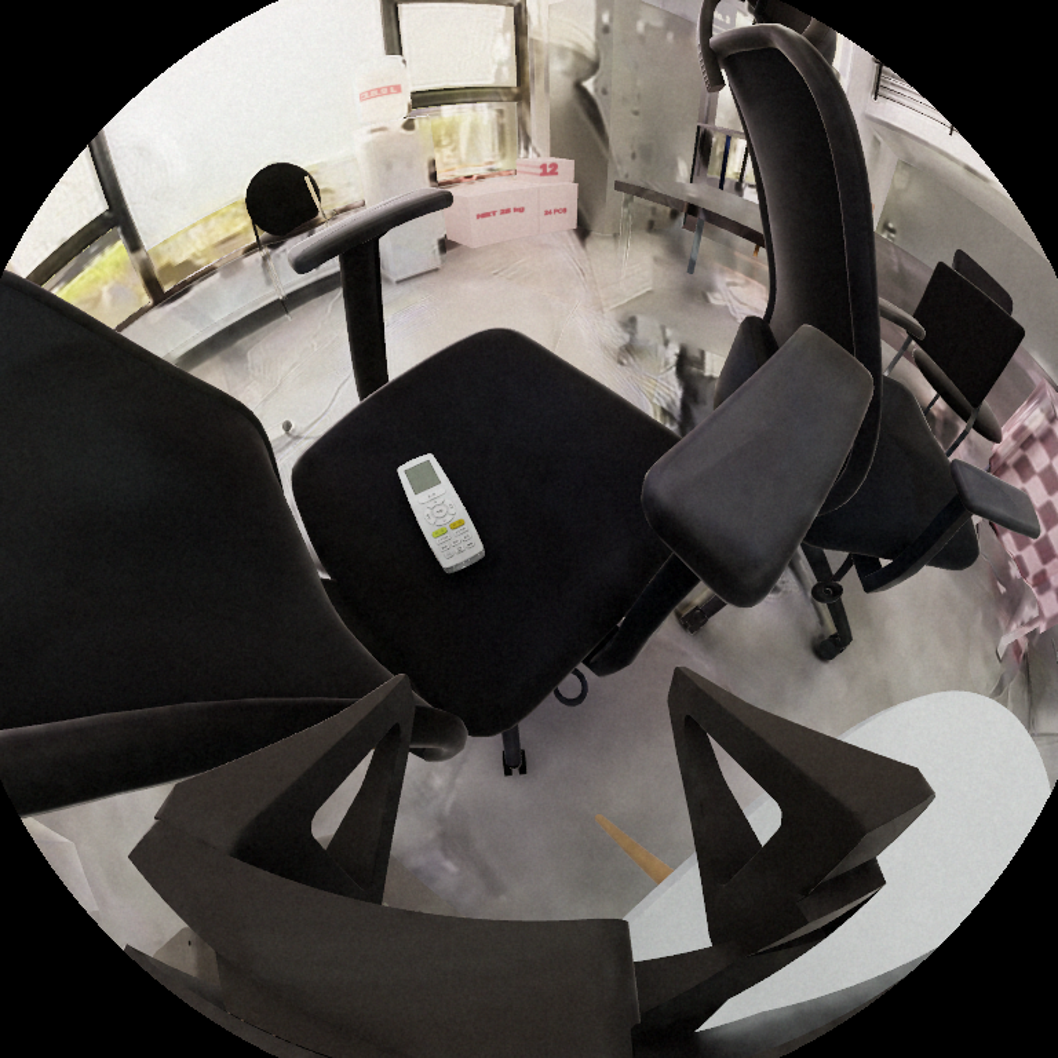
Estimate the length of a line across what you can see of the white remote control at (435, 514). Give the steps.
Actual size ≈ 5.0 cm
Edges: (418, 523), (461, 501)
Size in the image = sqrt((461 - 418)^2 + (523 - 501)^2) = 48 px
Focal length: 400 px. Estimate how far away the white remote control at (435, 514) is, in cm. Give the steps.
Depth = focal length * actual size / size in the image = 400 * 5.0 / 48 = 41.7 cm
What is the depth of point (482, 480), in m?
0.476
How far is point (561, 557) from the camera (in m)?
0.422
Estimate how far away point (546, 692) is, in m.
0.374
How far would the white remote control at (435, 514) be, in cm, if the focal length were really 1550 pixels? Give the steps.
Depth = focal length * actual size / size in the image = 1550 * 5.0 / 48 = 161.5 cm
